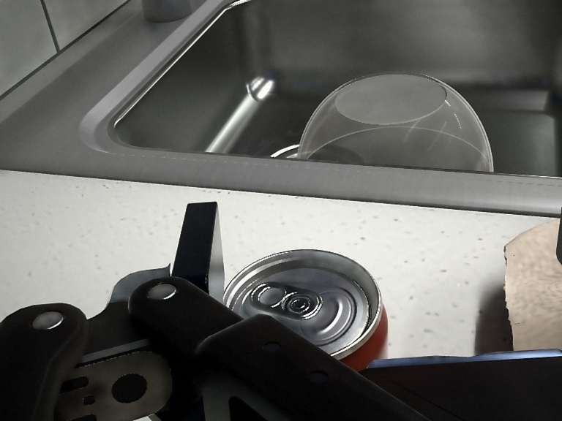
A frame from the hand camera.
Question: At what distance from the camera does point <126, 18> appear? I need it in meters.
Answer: Around 0.782 m.

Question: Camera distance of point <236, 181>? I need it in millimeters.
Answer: Around 469 mm.

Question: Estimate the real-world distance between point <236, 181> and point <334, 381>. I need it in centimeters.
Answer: Around 38.8 cm.

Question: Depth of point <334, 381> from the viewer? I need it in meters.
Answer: Around 0.085 m.

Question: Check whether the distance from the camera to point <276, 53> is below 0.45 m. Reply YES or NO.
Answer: NO.

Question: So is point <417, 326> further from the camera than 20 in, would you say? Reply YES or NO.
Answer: NO.

